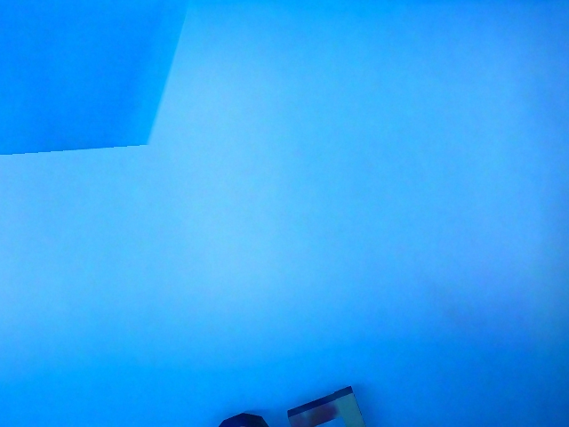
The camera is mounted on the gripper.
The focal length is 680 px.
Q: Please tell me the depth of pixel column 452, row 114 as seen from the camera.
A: 9.4 centimetres
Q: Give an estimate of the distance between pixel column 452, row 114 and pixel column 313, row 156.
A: 2.0 centimetres
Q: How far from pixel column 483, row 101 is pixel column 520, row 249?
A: 2.1 centimetres
